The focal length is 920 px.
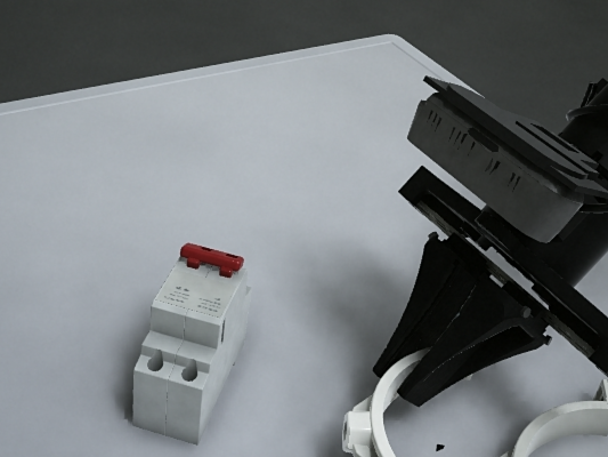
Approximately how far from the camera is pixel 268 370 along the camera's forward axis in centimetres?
48.3

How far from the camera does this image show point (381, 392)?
0.427 m

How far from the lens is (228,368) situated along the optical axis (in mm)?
468

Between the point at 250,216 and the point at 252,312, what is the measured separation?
0.090 metres

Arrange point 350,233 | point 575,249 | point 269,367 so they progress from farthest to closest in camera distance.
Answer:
point 350,233 > point 269,367 > point 575,249

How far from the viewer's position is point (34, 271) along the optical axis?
0.522 metres

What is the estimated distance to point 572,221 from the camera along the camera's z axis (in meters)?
0.411

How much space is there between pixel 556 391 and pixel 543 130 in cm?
15.8

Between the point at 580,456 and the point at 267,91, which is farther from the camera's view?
the point at 267,91

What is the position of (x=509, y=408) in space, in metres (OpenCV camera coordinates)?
(0.107, 0.094, 0.483)

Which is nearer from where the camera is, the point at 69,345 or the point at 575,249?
the point at 575,249

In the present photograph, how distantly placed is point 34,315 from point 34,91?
1.725m

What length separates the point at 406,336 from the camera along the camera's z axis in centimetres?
44.4

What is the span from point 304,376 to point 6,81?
1839 mm

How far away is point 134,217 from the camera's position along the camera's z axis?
57.3cm

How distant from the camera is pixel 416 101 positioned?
2.417 ft

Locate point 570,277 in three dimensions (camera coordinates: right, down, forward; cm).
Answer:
(12.3, 2.2, 42.6)
